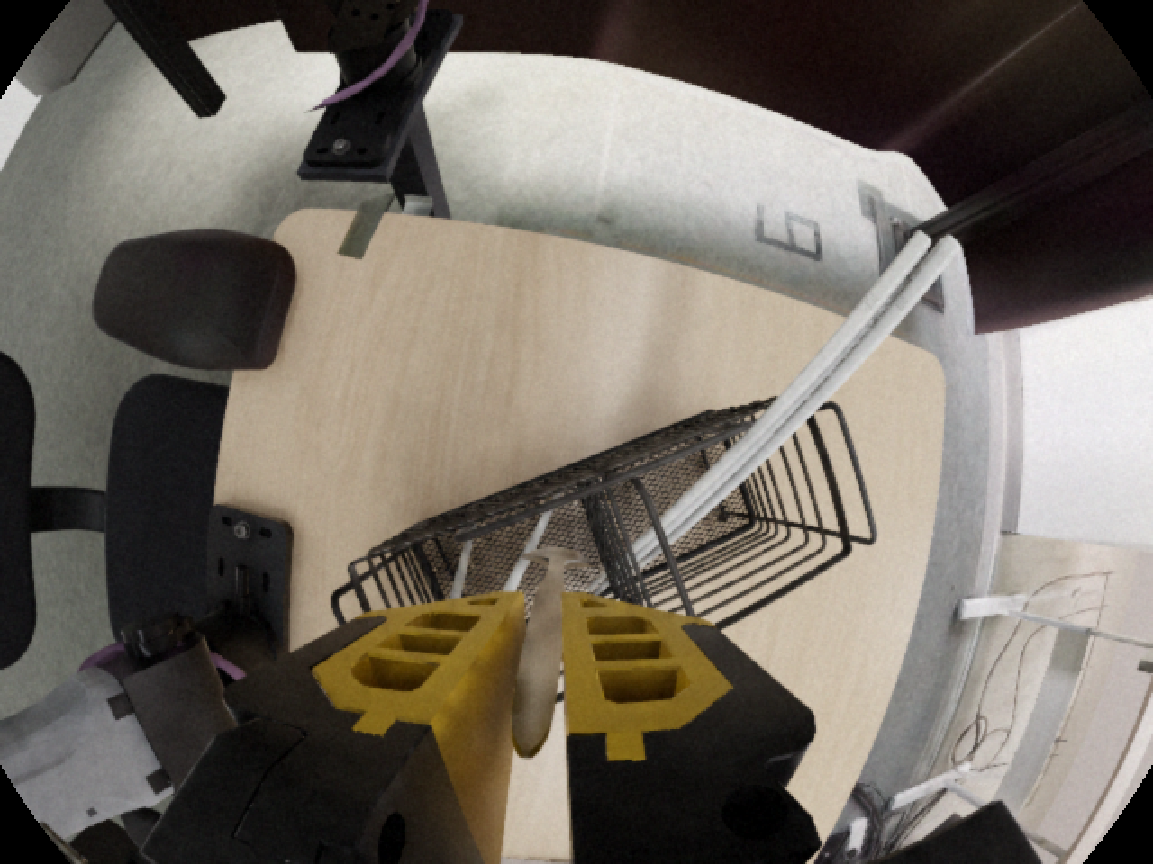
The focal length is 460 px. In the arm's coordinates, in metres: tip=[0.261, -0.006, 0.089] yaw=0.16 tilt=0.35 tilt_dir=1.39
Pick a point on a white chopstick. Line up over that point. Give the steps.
White chopstick: pixel (943, 252)
Going straight down, the gripper lands at: (529, 518)
Error right in the picture: about 0.139 m
Error up in the picture: about 0.107 m
Picture right, in the arm's axes = (cos(yaw), sin(yaw)) = (cos(0.16), sin(0.16)) = (0.987, 0.159)
Picture up, in the arm's axes = (-sin(yaw), cos(yaw)) = (-0.159, 0.987)
Move = error right * picture right + error up * picture up = 0.139 * (0.987, 0.159) + 0.107 * (-0.159, 0.987) = (0.120, 0.128) m
New position = tip + move = (0.261, -0.006) + (0.120, 0.128) = (0.381, 0.122) m
Distance to move = sqrt(0.120^2 + 0.128^2) = 0.175 m
Already lined up (within 0.02 m)? 0.175 >= 0.02, so no
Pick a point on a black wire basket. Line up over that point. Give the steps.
Black wire basket: pixel (726, 423)
Going straight down, the gripper lands at: (529, 518)
Error right in the picture: about 0.074 m
Error up in the picture: about 0.049 m
Picture right, in the arm's axes = (cos(yaw), sin(yaw)) = (cos(0.16), sin(0.16)) = (0.987, 0.159)
Picture up, in the arm's axes = (-sin(yaw), cos(yaw)) = (-0.159, 0.987)
Move = error right * picture right + error up * picture up = 0.074 * (0.987, 0.159) + 0.049 * (-0.159, 0.987) = (0.065, 0.060) m
New position = tip + move = (0.261, -0.006) + (0.065, 0.060) = (0.326, 0.054) m
Distance to move = sqrt(0.065^2 + 0.060^2) = 0.088 m
Already lined up (within 0.02 m)? 0.088 >= 0.02, so no
